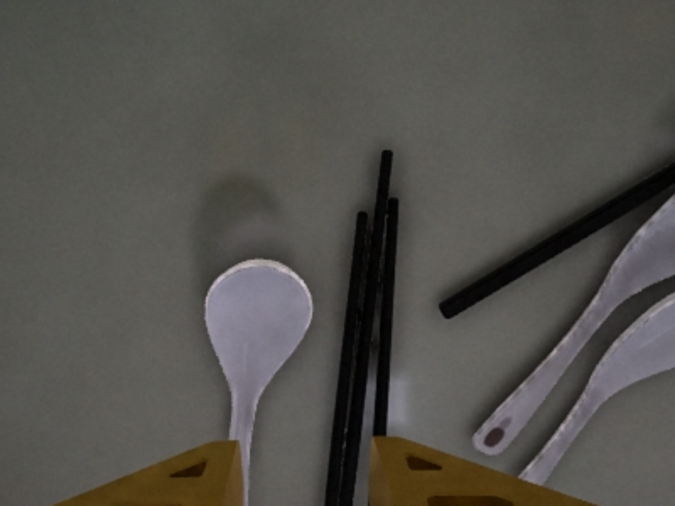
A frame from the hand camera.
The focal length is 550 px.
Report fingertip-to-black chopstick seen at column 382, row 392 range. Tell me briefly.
Close to 0.154 meters.
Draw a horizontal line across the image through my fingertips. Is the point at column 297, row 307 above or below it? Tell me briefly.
The point at column 297, row 307 appears above the fingertips in the image.
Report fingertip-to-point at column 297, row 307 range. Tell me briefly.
Close to 0.117 meters.
